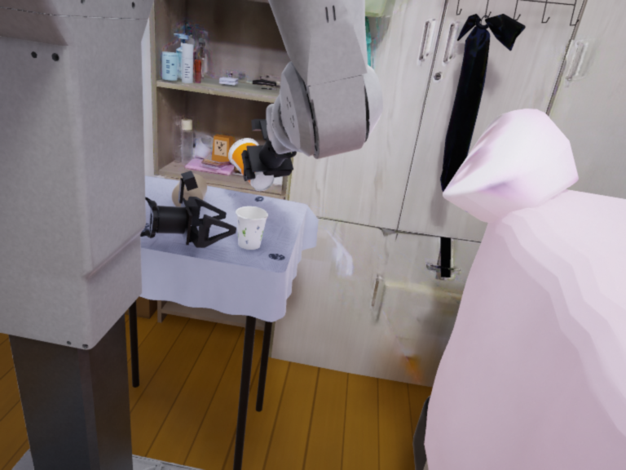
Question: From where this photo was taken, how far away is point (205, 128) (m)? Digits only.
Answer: 1.84

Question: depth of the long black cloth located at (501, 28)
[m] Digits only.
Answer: 1.15

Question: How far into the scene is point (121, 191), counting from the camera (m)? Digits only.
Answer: 0.60

